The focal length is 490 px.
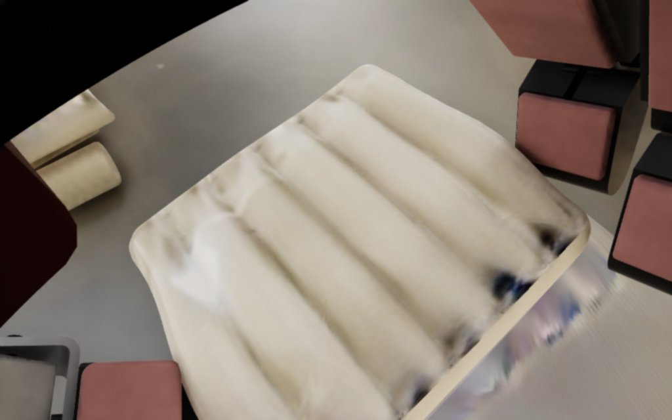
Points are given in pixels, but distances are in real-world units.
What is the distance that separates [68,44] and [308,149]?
12.0 cm

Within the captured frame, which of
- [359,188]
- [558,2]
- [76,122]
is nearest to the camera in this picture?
[558,2]

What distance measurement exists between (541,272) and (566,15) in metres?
0.055

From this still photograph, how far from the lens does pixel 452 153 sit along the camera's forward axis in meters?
0.133

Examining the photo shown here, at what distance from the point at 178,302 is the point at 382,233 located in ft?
0.171

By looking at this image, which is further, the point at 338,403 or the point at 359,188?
the point at 359,188

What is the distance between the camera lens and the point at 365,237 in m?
0.122

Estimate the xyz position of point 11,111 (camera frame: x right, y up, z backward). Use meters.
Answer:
(-0.011, 0.003, -0.017)

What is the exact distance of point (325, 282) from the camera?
11.6 centimetres

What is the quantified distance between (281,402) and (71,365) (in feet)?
0.151

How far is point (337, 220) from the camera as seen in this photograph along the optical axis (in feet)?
0.415

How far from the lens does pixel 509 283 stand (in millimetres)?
112

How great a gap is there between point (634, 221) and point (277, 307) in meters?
0.080

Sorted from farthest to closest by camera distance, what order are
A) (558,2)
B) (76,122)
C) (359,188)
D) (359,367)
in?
(76,122)
(359,188)
(359,367)
(558,2)

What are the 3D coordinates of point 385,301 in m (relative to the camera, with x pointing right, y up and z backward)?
(0.011, -0.021, -0.112)

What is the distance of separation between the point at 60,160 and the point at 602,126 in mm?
191

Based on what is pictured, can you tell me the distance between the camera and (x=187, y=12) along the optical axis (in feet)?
0.058

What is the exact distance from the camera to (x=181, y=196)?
0.455 ft

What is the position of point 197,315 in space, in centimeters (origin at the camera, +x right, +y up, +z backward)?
(-3.3, -2.5, -11.6)

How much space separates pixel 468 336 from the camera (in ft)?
0.352

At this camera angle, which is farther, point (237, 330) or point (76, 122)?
point (76, 122)

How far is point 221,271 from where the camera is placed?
122mm
